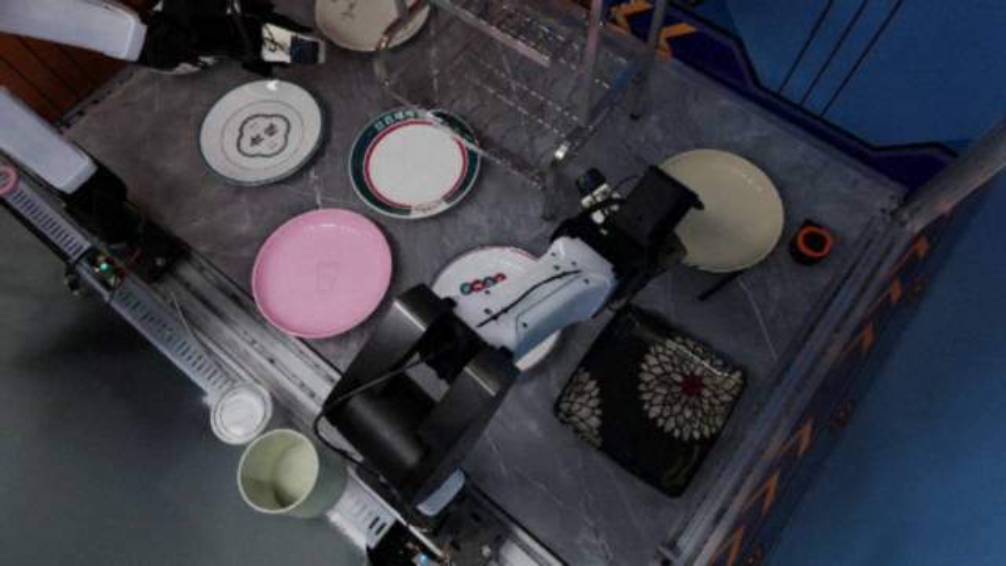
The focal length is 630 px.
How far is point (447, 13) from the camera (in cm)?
108.9
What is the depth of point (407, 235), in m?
0.932
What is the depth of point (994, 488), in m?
0.376
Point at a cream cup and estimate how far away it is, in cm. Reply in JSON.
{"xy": [272, 481], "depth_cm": 79.8}
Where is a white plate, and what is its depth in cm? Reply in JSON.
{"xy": [274, 142], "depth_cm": 99.4}
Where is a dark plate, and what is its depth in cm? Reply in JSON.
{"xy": [682, 400], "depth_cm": 81.7}
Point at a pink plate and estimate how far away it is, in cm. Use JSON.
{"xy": [318, 277], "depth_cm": 90.5}
